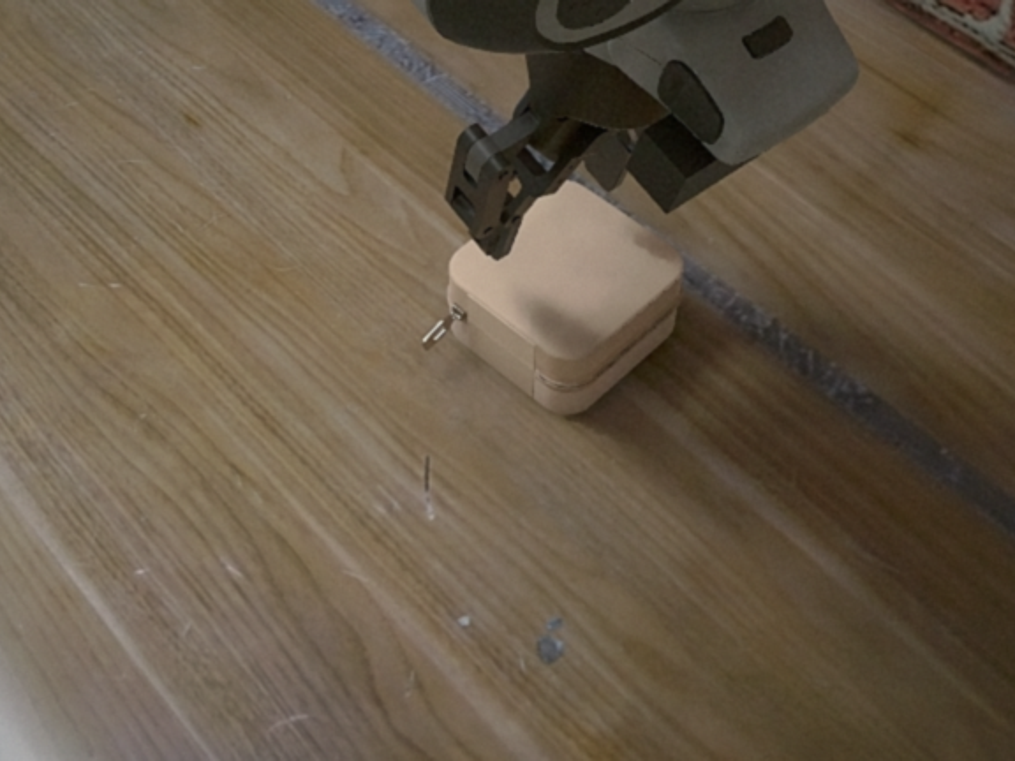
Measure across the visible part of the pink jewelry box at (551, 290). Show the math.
Real span ≈ 11.8 cm
Opposite edges: (462, 247), (659, 343)
Span in the image = √((659 − 462)² + (343 − 247)²) = 219 px
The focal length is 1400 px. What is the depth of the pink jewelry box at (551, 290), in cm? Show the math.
Depth = focal length × real span ÷ span in the image = 1400 × 11.8 ÷ 219 = 75.4 cm
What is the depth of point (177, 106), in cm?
88.1
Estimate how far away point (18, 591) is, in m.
0.685
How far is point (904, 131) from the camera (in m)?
0.851
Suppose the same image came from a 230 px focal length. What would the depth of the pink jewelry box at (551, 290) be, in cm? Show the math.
Depth = focal length × real span ÷ span in the image = 230 × 11.8 ÷ 219 = 12.4 cm
